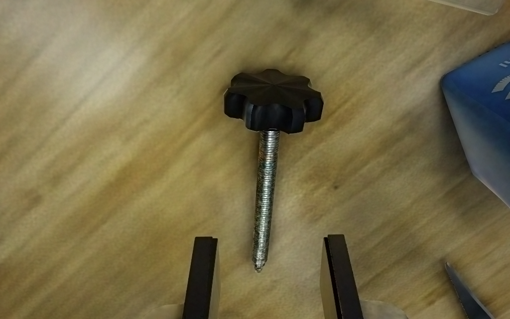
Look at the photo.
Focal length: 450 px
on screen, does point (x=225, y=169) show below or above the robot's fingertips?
Point (x=225, y=169) appears above the robot's fingertips in the photo.
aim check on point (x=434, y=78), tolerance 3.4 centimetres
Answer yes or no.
No
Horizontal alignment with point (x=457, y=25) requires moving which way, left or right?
Relative to the end effector, point (x=457, y=25) falls on the right.
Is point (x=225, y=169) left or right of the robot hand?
Relative to my fingers, point (x=225, y=169) is on my left.
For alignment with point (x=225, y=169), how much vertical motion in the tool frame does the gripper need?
In the end effector frame, the vertical misalignment between the approach axis and point (x=225, y=169) is 0.1 centimetres up.
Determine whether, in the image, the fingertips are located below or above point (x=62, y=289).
The fingertips appear above point (x=62, y=289) in the image.
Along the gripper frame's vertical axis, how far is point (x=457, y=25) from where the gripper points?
Measured in the wrist cam image, point (x=457, y=25)'s vertical distance from the end effector's aim line is 6.1 centimetres up.
